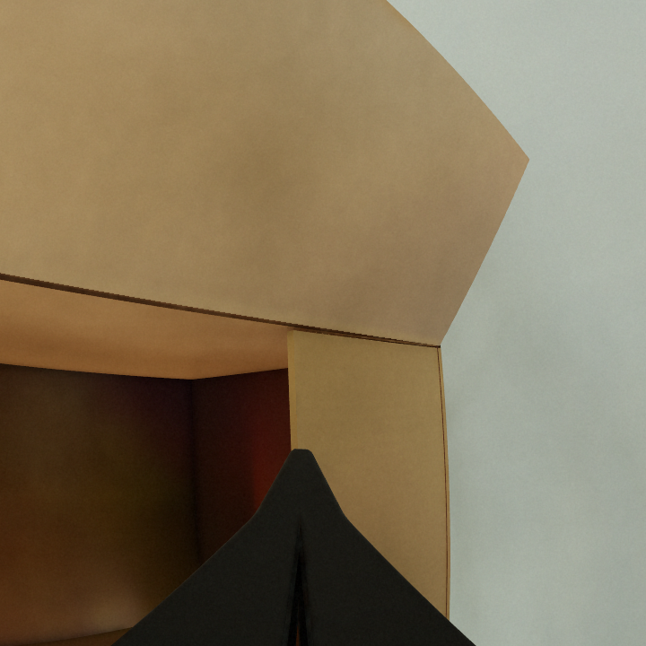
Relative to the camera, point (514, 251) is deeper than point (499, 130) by 23.3 cm.
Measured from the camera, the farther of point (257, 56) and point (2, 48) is point (257, 56).
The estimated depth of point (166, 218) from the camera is 15.0 cm.
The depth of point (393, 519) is 25.5 cm.
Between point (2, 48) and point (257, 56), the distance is 8.6 cm.
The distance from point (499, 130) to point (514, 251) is 26.0 cm.
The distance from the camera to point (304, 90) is 15.8 cm.
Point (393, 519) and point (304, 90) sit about 23.4 cm from each other.
